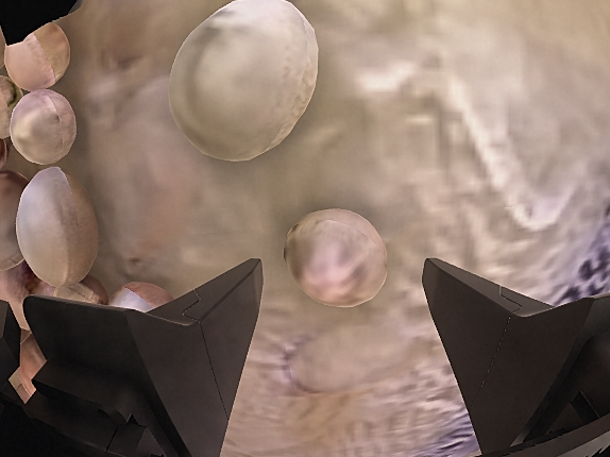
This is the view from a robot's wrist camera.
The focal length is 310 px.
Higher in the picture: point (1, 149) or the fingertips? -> point (1, 149)
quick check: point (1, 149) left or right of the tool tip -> left
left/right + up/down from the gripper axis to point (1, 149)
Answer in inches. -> 6.8 in to the left, 2.3 in up
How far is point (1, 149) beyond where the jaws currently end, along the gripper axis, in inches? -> about 0.2 in
